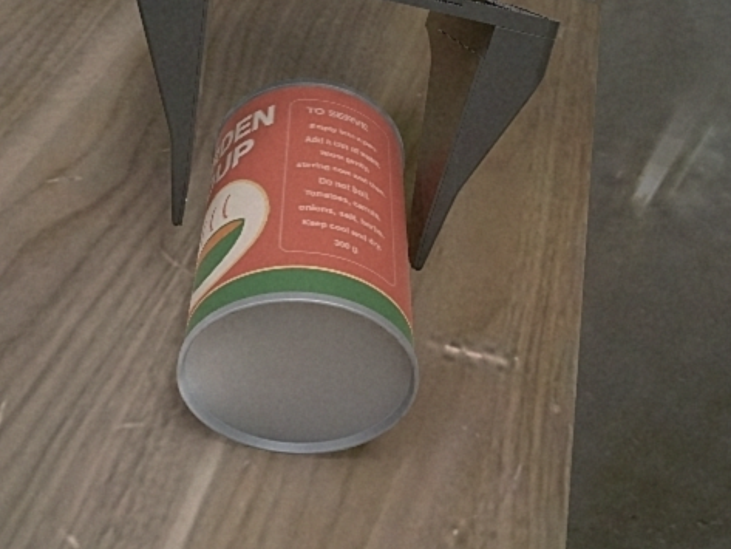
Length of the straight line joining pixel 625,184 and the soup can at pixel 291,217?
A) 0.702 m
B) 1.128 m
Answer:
A
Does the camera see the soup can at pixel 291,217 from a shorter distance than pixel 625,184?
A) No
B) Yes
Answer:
B
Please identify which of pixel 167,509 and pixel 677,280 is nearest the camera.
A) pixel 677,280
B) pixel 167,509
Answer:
B
